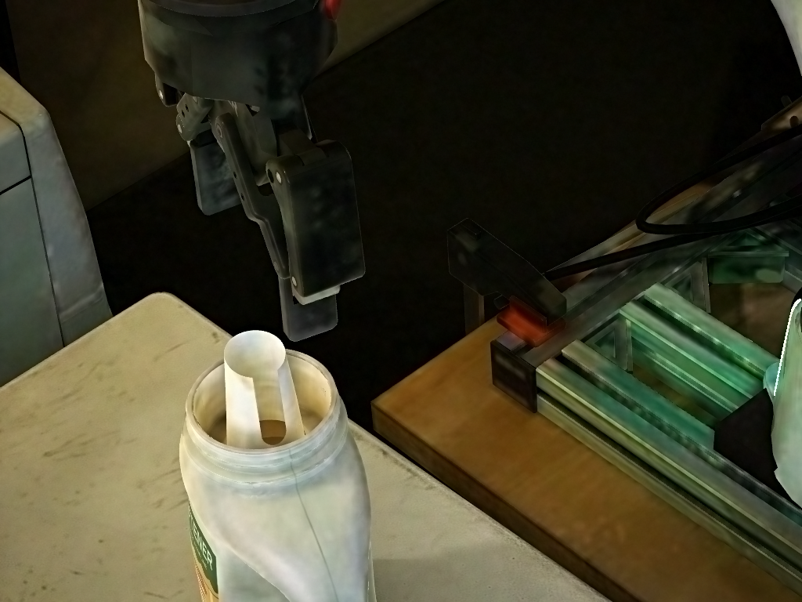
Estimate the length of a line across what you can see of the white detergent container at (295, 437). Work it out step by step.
Actual size ≈ 8.1 cm
Edges: (181, 473), (363, 463)
Apparent size = √((363 − 181)² + (473 − 463)²) = 182 px
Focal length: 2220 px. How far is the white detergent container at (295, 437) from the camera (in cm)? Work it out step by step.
Depth = focal length × actual size / apparent size = 2220 × 8.1 / 182 = 98.8 cm
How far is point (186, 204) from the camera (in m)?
2.85
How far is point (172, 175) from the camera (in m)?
2.89
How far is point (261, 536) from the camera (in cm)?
96.5
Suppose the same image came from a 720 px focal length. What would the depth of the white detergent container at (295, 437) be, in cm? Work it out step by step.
Depth = focal length × actual size / apparent size = 720 × 8.1 / 182 = 32.0 cm
